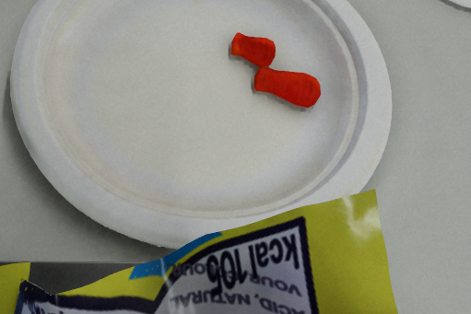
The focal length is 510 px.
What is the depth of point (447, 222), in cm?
19.2
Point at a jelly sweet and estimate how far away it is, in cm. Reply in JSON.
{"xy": [288, 87], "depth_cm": 20.8}
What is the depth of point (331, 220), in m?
0.082
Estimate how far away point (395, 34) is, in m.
0.237
